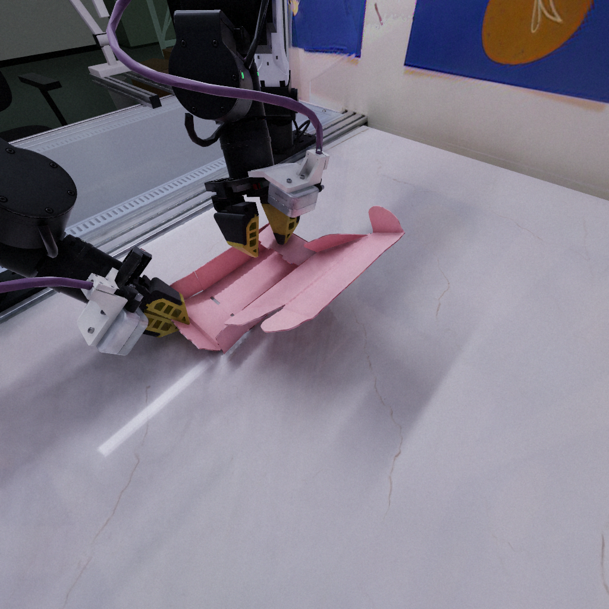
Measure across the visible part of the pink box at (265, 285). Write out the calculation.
Actual size ≈ 27.4 cm
Edges: (185, 337), (387, 209)
Size in pixels = sqrt((387 - 185)^2 + (337 - 209)^2) = 239 px
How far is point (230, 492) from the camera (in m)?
0.271
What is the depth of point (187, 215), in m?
0.544
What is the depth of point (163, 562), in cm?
24.0
